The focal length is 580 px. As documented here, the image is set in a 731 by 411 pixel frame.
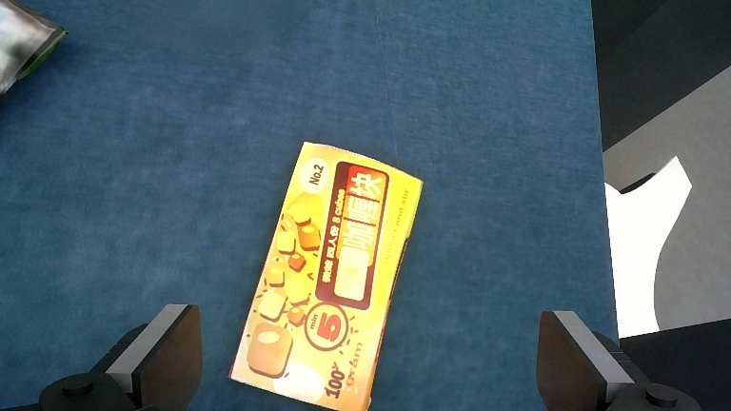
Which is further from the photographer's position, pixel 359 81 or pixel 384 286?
pixel 359 81

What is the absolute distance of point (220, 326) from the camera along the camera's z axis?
33.2 cm

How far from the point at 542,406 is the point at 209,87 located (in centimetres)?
29.5

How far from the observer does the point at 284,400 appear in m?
0.327

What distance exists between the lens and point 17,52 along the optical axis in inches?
12.85

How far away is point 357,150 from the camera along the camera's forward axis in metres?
0.388

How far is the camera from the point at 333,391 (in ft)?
1.042

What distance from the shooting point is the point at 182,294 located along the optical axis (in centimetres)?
33.3

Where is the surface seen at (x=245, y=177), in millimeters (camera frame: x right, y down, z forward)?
(-76, -18, 365)

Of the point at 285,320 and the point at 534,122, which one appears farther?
the point at 534,122

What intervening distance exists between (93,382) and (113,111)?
29.5cm

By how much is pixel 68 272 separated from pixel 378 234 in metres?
0.179

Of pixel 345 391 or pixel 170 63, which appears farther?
pixel 170 63

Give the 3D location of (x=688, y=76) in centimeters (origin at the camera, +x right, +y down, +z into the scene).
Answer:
(41.7, -16.7, 74.3)

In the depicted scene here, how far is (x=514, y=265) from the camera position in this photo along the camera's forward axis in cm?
38.6

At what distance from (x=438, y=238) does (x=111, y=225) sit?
0.202m

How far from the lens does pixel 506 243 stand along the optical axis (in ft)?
1.281
